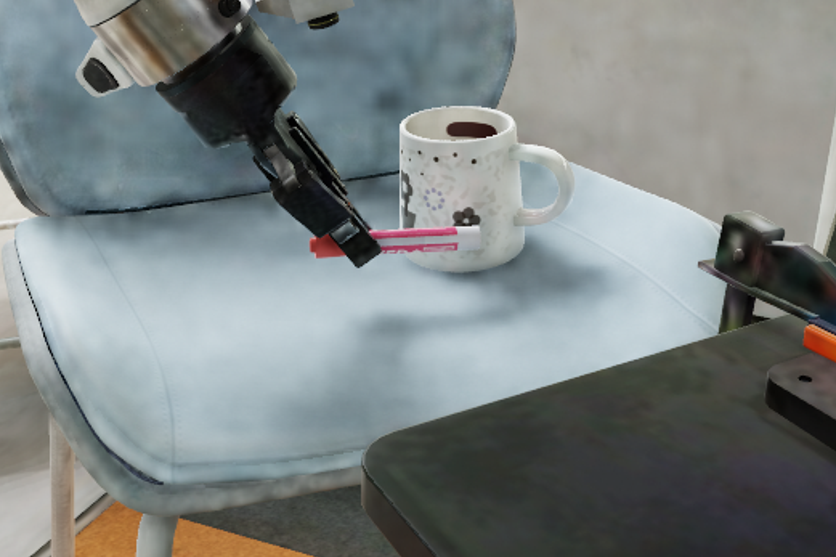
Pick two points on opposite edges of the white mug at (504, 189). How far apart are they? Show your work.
True size ~ 13.2 cm
Edge pixels: (399, 189), (574, 189)
Size in the image = 574 - 399 = 175 px
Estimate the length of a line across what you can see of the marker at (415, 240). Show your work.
True size ~ 7.3 cm
Edge pixels: (377, 242), (481, 237)
Size in the image = sqrt((481 - 377)**2 + (242 - 237)**2) = 104 px
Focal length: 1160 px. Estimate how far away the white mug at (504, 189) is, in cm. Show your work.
Distance from the camera = focal length * true size / size in the image = 1160 * 13.2 / 175 = 87.5 cm
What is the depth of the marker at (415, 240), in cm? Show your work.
Distance from the camera = focal length * true size / size in the image = 1160 * 7.3 / 104 = 81.4 cm
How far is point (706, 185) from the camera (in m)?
1.87
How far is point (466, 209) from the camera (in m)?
0.85
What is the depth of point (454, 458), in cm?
39.9
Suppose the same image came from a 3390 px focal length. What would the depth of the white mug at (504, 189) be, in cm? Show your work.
Distance from the camera = focal length * true size / size in the image = 3390 * 13.2 / 175 = 255.7 cm
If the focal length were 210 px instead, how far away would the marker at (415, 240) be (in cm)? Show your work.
Distance from the camera = focal length * true size / size in the image = 210 * 7.3 / 104 = 14.7 cm
